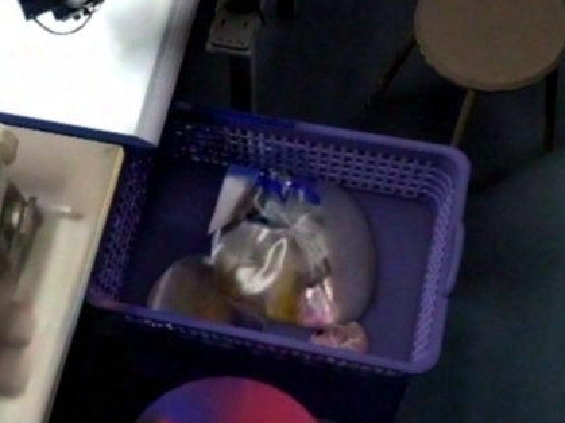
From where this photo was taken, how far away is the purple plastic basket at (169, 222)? 2.28 meters
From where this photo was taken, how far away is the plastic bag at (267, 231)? 2.18 meters
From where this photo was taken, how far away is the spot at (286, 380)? 2.30 meters
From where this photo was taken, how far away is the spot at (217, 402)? 2.04 meters
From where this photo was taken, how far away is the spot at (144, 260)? 2.25 meters
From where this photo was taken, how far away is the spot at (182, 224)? 2.28 meters
